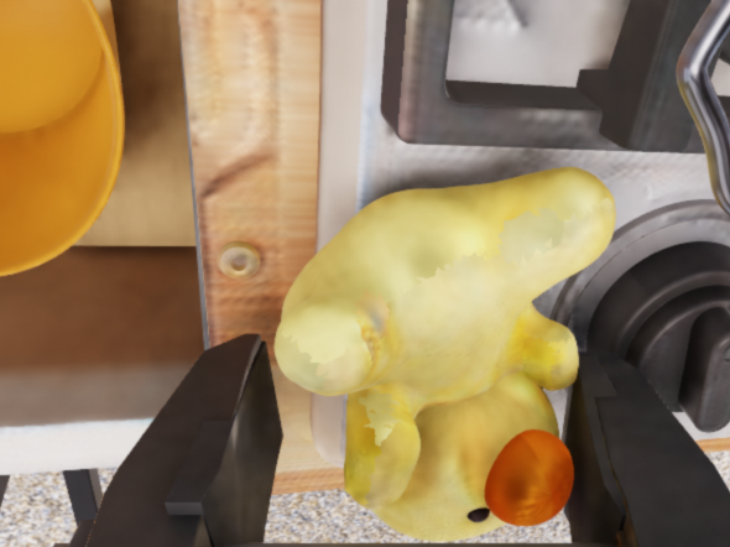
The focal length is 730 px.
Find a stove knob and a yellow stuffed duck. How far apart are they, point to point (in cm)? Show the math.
Stove knob: pixel (681, 303), depth ≈ 12.8 cm
Yellow stuffed duck: pixel (449, 472), depth ≈ 11.3 cm
Gap across the image ≈ 4.9 cm
Depth gap = 12.8 - 11.3 = 1.5 cm
Distance = sqrt(gap across the image^2 + depth gap^2) = sqrt(4.9^2 + 1.5^2) = 5.1 cm
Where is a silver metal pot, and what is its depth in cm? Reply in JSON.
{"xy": [697, 88], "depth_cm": 6.8}
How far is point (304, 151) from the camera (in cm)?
12.0
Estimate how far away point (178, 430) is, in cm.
10.4
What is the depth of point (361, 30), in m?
0.101
